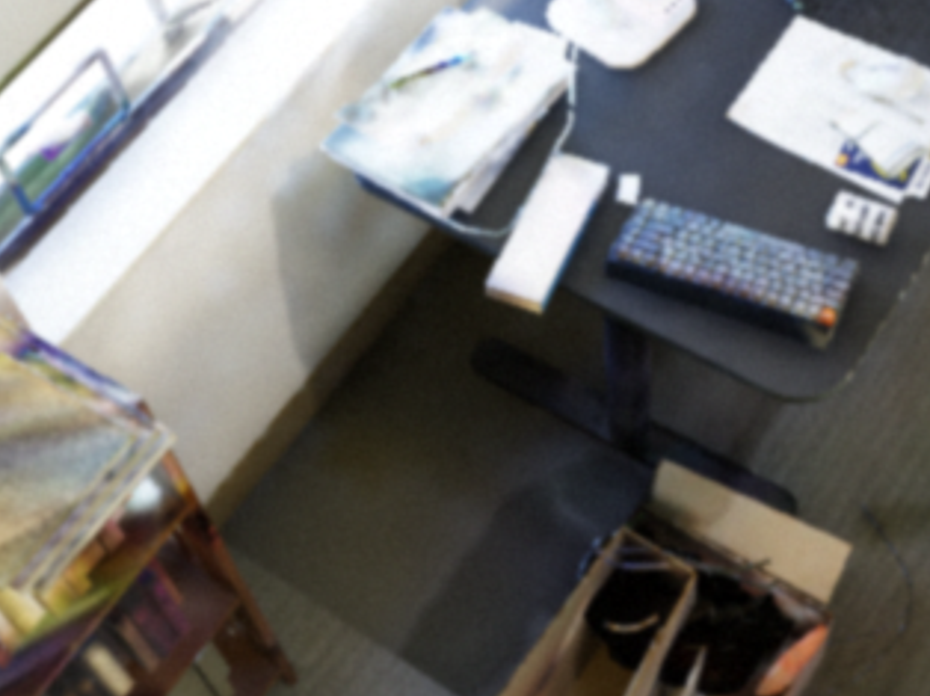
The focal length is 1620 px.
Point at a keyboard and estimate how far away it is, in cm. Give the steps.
Position in the image: (736, 285)
Edge pixels: (622, 233), (843, 307)
Apparent size = sqrt((843 - 622)^2 + (307 - 233)^2) = 233 px
Physical size ≈ 31.0 cm
Distance from the camera = focal length * physical size / apparent size = 1620 * 31.0 / 233 = 215.5 cm
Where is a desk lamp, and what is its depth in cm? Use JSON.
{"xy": [629, 39], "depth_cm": 239.2}
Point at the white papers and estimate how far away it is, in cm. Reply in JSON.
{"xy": [768, 93], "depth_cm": 233.0}
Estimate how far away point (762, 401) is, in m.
2.923
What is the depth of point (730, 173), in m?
2.275
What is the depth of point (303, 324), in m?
2.814
